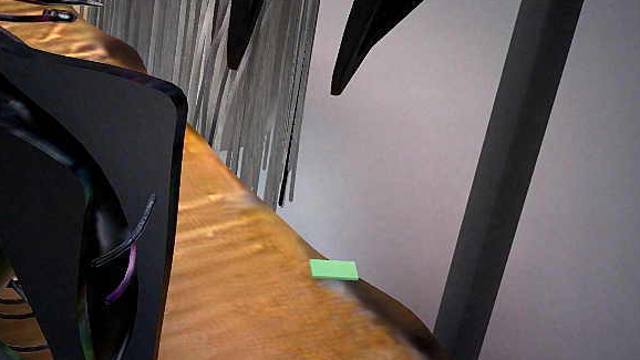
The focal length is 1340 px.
Compute the depth difference, point (105,54) minus the thin light green block at (330,273).
Point (105,54) is more remote from the camera than the thin light green block at (330,273) by 11.4 cm.
Which one is farther, camera-wise: point (336,273) or point (41,292)?
Given point (336,273) and point (41,292), the farther one from the lens is point (336,273).
Give me the depth of point (298,328).
Relative to the camera, point (298,328) sits at a depth of 46.1 cm.
Depth reading at point (313,312)?
In this image, the depth of point (313,312) is roughly 46.9 cm.
Say the depth of point (110,122).
Judging by eye, point (110,122) is 32.8 cm from the camera.
Depth estimate for point (240,307), please.
In camera coordinates, point (240,307) has a depth of 46.5 cm.
What is the distance between the thin light green block at (330,273) and point (298,328), measured point to point?
The thin light green block at (330,273) and point (298,328) sit about 3.2 cm from each other.
